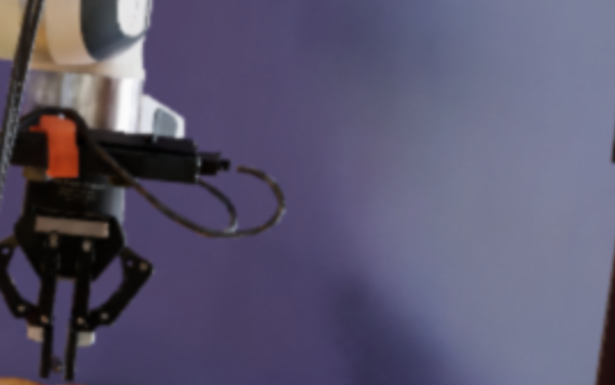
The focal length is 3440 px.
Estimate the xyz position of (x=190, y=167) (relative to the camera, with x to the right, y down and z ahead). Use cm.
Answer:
(-8.5, -1.8, 250.3)

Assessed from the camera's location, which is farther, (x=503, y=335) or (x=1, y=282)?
(x=503, y=335)

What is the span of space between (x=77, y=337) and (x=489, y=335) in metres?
0.566

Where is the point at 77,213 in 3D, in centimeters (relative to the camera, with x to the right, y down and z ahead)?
(-17.2, 1.5, 256.1)

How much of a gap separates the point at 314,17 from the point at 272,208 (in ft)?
0.558

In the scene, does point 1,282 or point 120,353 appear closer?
point 1,282

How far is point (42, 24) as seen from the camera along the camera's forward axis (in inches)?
96.99

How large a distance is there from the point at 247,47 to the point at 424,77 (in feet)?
0.522

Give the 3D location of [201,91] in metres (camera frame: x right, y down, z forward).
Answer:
(-0.091, -0.087, 2.964)

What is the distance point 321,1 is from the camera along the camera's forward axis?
9.753 feet

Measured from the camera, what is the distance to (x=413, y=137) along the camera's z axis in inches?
118.27

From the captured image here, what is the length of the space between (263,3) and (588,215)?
348 mm

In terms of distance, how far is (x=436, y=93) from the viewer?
3002 millimetres

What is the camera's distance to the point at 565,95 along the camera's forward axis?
3024 millimetres

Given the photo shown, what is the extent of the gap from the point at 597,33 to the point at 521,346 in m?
0.285

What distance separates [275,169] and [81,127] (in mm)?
505

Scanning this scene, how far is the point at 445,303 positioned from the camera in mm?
3029

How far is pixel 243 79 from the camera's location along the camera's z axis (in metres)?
2.969

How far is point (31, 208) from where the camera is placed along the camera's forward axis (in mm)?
2575

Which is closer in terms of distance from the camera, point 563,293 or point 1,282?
point 1,282

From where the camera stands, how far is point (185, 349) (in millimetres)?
2992
